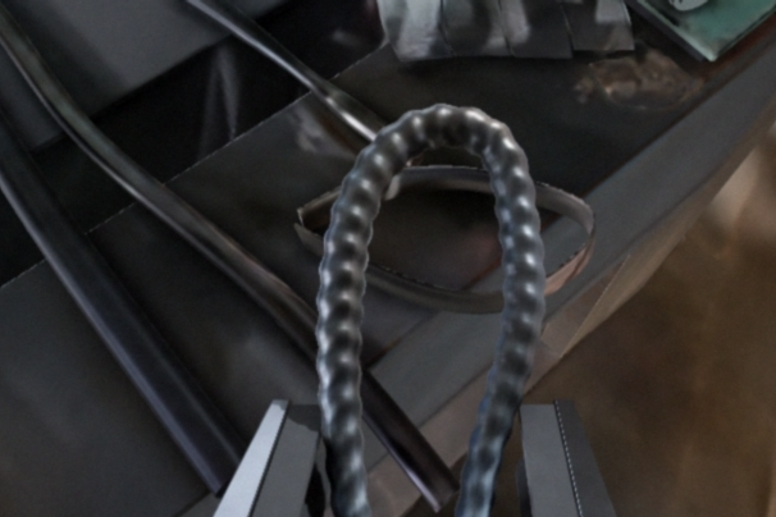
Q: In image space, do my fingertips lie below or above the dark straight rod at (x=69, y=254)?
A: The fingertips appear below the dark straight rod at (x=69, y=254) in the shot.
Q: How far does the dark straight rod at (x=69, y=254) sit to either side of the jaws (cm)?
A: Probably 18.1 cm to the left.
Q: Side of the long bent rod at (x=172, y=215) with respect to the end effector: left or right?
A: Pretty sure it's left.
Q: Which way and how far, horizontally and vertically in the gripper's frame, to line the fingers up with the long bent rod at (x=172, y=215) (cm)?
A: It's 13.8 cm to the left and 2.7 cm down in the gripper's frame.
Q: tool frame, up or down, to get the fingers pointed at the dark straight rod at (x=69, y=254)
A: In gripper coordinates, the vertical direction toward the dark straight rod at (x=69, y=254) is down.
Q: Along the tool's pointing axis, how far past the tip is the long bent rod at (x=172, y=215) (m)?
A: 0.209 m from the fingertips.
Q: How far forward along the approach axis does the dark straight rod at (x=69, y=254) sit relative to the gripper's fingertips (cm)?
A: Estimated 18.4 cm.
